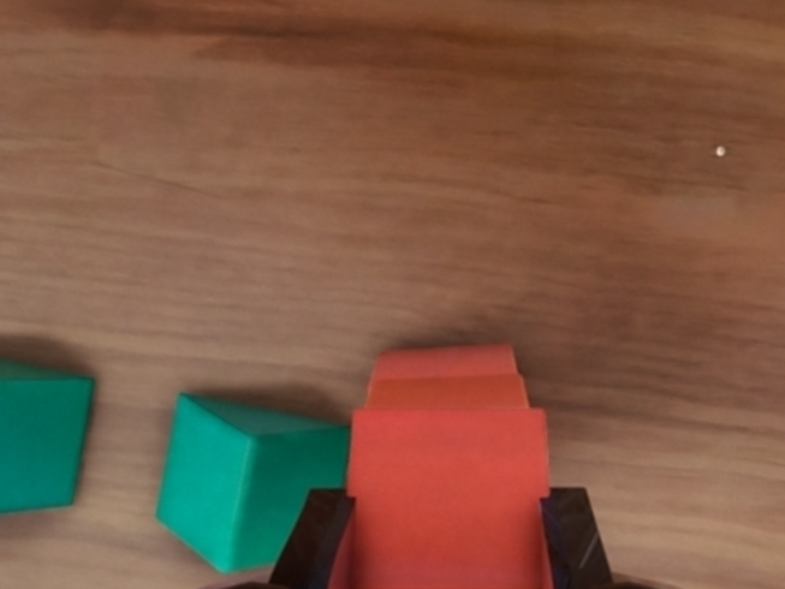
State whether the green triangular block at (6, 420) appears left or right of the gripper. left
I'd like to know the vertical offset, gripper frame, from my fingers' line to the green triangular block at (6, 420). In centimeters, please. up: 0.2
How far ahead of the fingertips, in the direction they point, is the green triangular block at (6, 420) (centimeters)? Leave out the unit. 6.1
